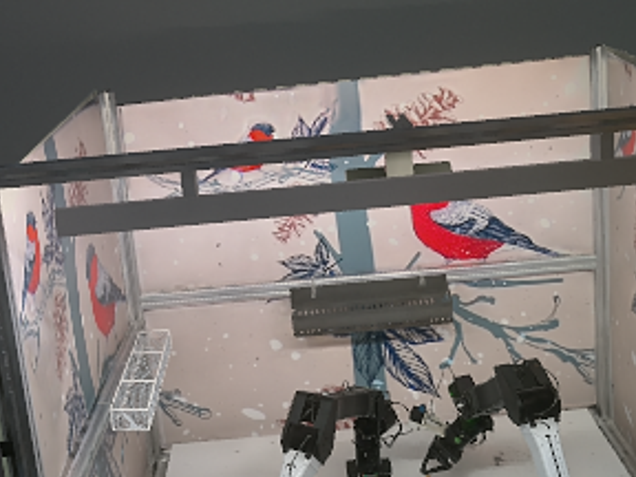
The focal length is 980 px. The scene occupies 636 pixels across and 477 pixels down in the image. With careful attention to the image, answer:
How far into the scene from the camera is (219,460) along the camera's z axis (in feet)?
8.307

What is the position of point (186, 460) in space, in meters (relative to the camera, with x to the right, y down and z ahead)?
(-0.339, 0.569, 2.544)

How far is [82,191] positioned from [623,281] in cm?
129.6

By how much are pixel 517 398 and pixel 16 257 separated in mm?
992

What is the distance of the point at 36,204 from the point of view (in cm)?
175.7

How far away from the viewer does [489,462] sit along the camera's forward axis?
2.428 meters

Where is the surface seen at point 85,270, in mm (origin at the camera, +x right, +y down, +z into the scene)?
(-504, 69, 2103)

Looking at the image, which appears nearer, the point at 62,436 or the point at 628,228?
the point at 62,436

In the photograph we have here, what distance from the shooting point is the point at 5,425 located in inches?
59.25

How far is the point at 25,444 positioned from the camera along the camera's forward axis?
1496 mm

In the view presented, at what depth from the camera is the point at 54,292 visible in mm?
1823

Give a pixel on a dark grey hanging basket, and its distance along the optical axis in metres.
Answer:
(316, 301), 2.518 metres

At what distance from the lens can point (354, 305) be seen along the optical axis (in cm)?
251.4

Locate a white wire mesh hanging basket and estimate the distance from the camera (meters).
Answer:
[162,367], 2.287 meters

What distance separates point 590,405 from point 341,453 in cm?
69.8

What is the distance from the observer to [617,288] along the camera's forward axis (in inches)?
97.10

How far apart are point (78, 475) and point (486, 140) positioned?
956mm

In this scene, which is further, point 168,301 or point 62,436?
point 168,301
